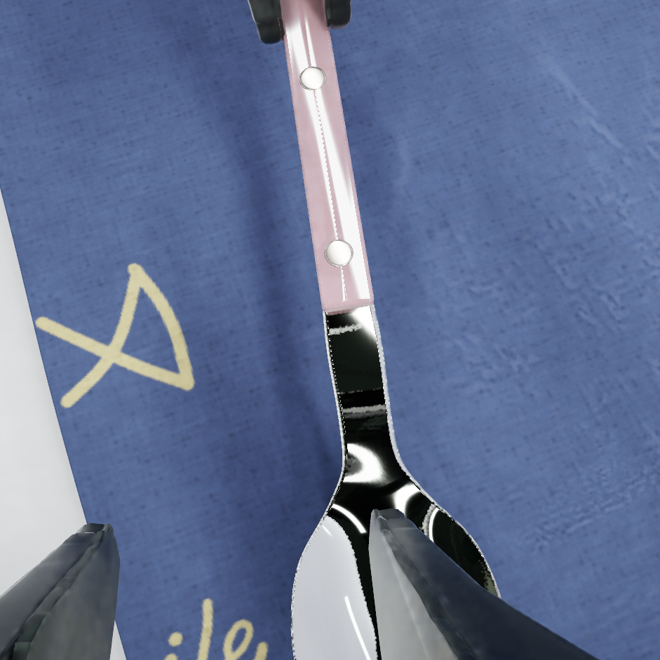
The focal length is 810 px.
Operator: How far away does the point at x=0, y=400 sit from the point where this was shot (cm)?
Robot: 26.6 centimetres.
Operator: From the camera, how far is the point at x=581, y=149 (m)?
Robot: 0.295 metres.
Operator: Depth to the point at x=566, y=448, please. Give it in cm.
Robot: 26.2 centimetres.
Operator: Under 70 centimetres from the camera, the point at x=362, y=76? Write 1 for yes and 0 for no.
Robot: 1
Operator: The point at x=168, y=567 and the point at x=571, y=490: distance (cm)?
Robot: 12.8 centimetres.
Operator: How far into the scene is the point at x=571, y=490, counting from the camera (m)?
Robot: 0.258 metres.
